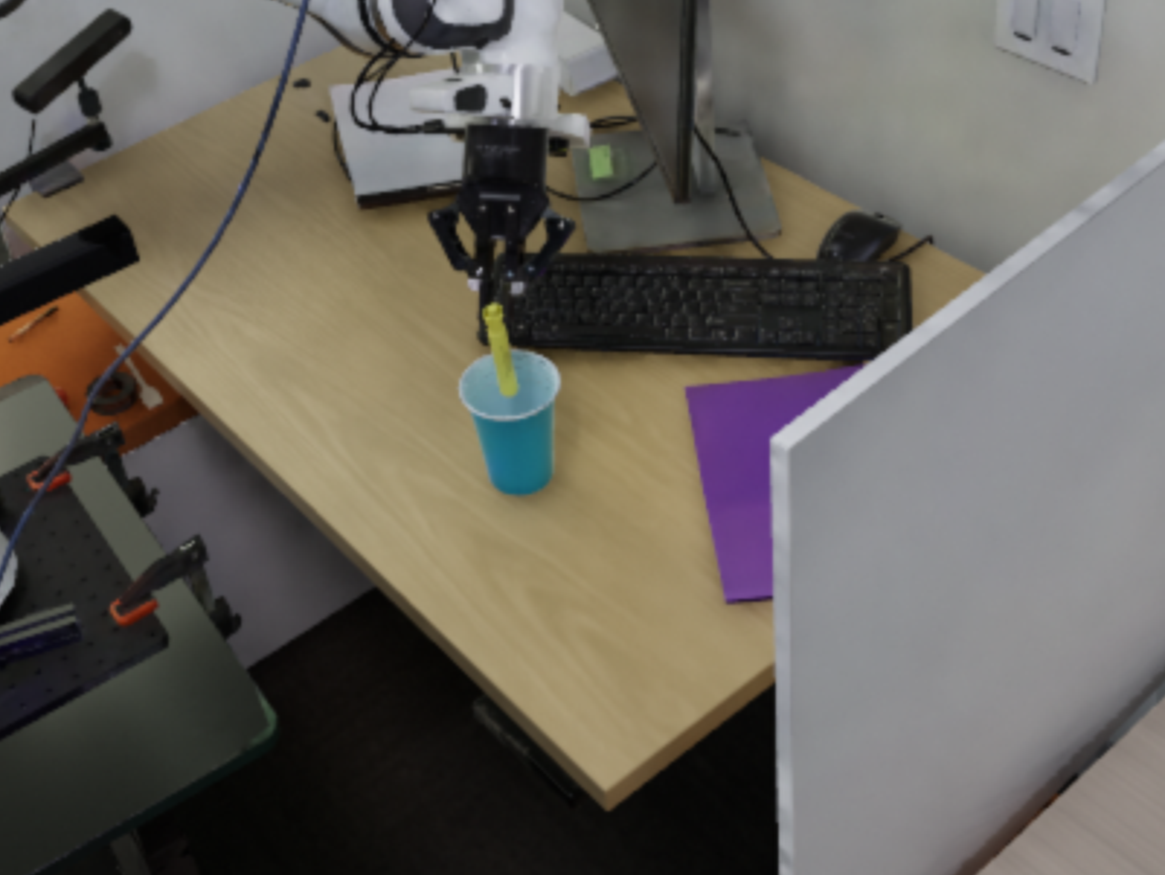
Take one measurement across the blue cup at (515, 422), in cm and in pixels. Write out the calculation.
True size ≈ 7.6 cm
Endpoints: (474, 422), (554, 422)
Size in the image = 554 - 474 = 80 px
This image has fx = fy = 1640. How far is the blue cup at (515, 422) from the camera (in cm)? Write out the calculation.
Depth = focal length · true size / size in the image = 1640 · 7.6 / 80 = 155.8 cm
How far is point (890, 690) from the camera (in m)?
1.07
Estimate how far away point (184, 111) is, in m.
2.28
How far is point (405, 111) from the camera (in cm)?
216.1
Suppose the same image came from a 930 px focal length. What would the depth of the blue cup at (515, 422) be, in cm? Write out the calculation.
Depth = focal length · true size / size in the image = 930 · 7.6 / 80 = 88.3 cm
